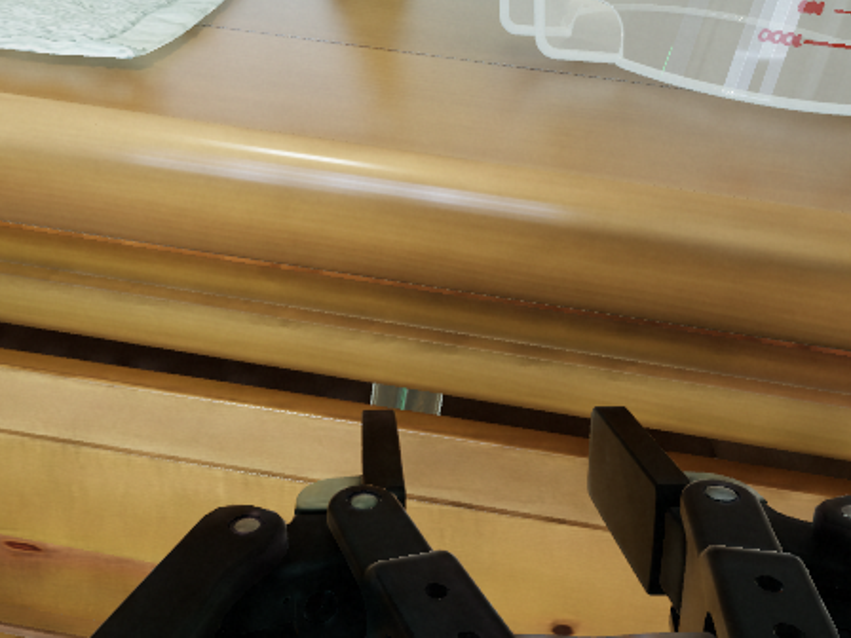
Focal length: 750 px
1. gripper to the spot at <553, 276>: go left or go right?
Right
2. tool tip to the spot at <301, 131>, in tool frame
2 inches left, 3 inches up, 1 inch forward
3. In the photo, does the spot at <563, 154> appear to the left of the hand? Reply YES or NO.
NO
